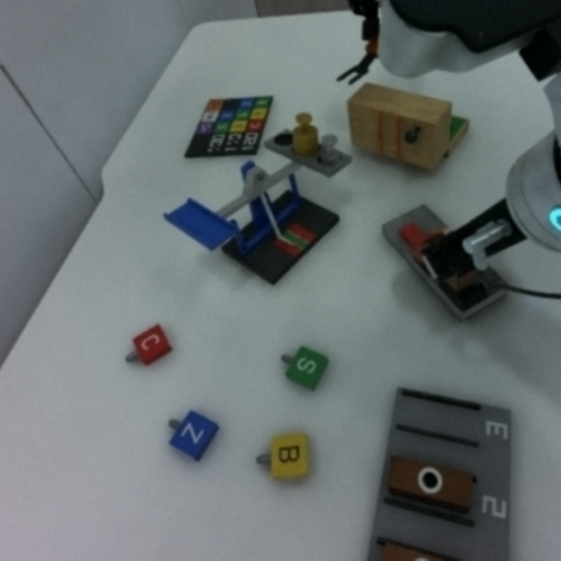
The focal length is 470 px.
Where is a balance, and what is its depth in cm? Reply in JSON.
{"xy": [280, 234], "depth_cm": 44.3}
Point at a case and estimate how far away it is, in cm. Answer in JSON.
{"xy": [380, 111], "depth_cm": 46.2}
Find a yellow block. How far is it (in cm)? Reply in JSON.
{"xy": [291, 461], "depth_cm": 31.1}
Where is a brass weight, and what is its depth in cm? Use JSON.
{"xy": [299, 136], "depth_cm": 43.1}
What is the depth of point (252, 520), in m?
0.300
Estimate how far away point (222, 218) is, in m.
0.381
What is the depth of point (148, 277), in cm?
44.8
